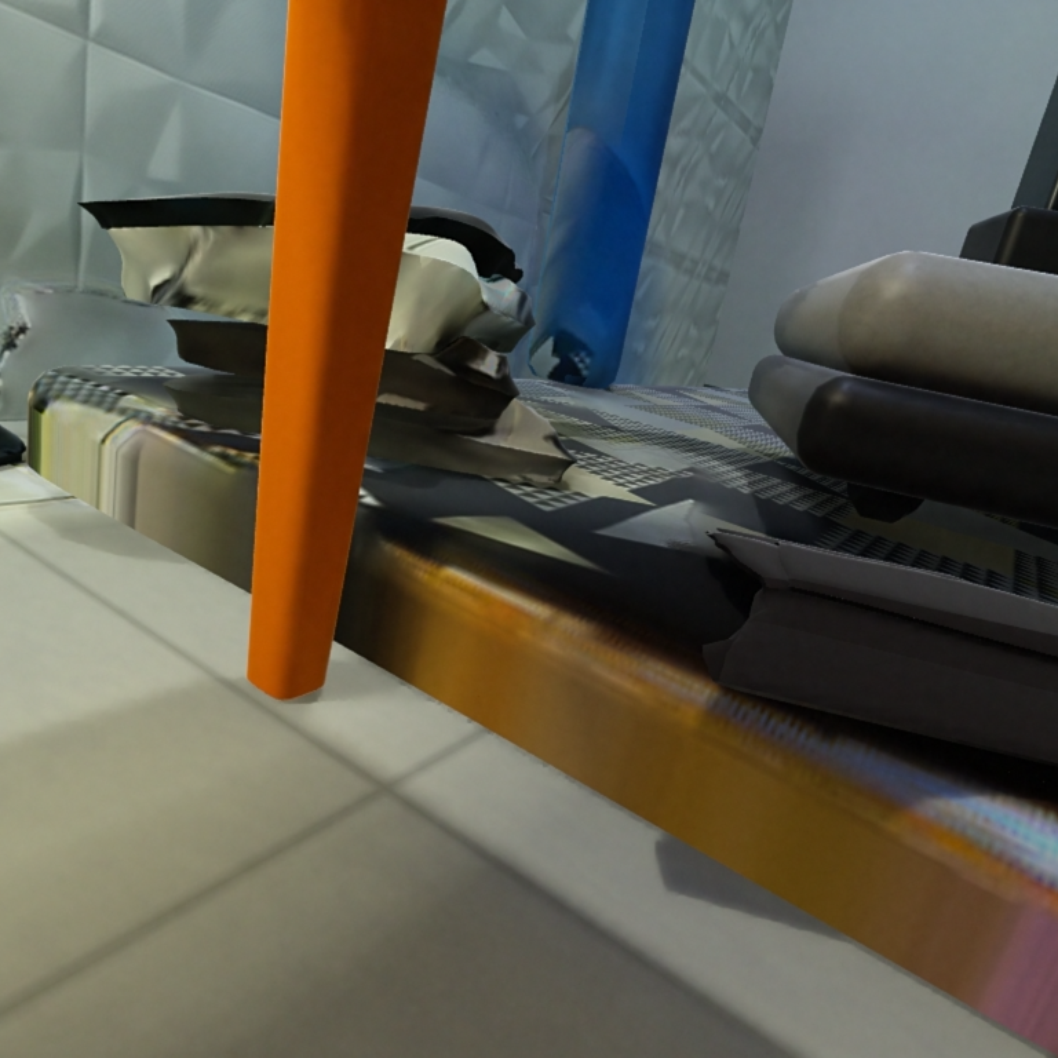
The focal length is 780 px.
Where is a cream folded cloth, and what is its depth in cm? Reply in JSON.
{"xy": [201, 255], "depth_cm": 47.9}
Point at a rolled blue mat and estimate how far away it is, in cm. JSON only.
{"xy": [652, 51], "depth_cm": 116.6}
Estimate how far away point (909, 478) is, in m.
0.51
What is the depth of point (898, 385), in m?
0.52
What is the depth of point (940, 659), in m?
0.34
